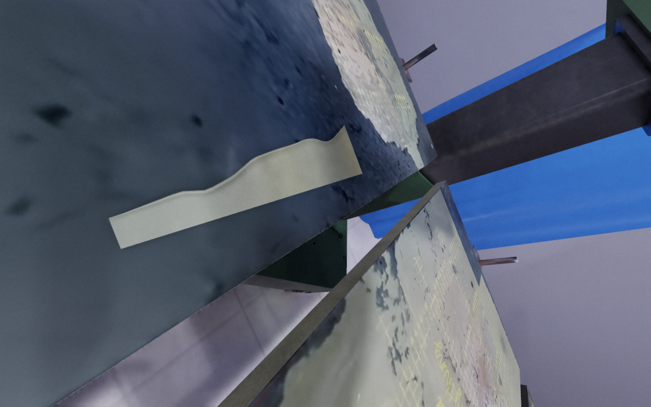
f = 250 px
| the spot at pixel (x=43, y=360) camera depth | 77 mm. |
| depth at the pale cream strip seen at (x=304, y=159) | 193 mm. |
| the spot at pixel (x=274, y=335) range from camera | 1133 mm. |
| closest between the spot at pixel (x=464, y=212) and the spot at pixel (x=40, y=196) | The spot at pixel (x=40, y=196). |
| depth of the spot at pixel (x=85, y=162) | 98 mm. |
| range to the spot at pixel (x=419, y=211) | 342 mm. |
